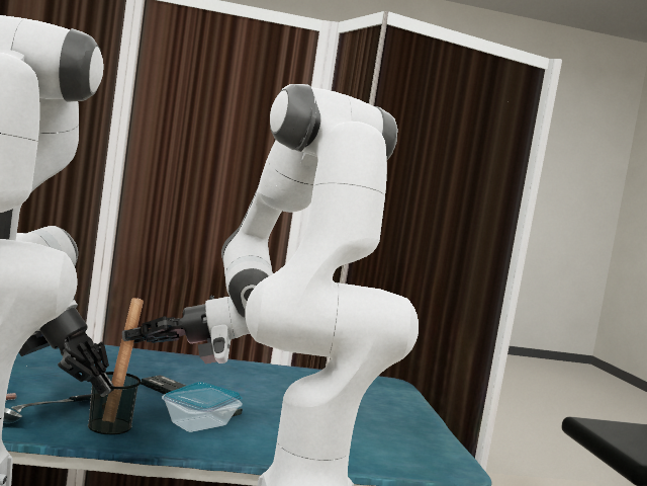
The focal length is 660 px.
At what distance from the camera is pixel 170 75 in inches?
83.35

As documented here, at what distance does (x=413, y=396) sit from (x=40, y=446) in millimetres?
1010

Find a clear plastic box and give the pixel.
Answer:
(184, 420)

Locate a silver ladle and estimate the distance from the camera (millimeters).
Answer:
(14, 417), 1223 millimeters

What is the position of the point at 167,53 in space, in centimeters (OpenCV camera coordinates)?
(-50.1, -60.8, 210.8)

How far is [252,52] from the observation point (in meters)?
2.143

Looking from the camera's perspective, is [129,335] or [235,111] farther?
[235,111]

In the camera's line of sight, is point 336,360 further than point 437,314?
No

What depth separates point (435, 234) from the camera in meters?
2.124

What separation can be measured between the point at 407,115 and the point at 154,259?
3.089ft

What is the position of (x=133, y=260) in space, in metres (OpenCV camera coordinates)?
(-0.622, 0.058, 2.155)

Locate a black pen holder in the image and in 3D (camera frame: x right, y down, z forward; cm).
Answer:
[119,400], at (-39.2, 30.2, 126.4)

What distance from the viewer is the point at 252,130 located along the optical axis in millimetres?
2168

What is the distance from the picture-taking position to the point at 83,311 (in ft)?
6.987

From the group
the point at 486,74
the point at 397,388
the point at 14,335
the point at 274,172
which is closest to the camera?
the point at 14,335

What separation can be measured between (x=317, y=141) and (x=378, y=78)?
3.359ft

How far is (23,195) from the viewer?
88.7cm

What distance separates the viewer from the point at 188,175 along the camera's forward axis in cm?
215.5

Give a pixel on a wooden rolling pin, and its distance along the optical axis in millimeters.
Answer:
(123, 348), 1331 millimeters

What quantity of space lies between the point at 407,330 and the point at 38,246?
528 millimetres

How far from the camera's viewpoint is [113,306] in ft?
7.092

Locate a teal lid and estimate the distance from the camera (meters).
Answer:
[202, 395], 1.383 meters
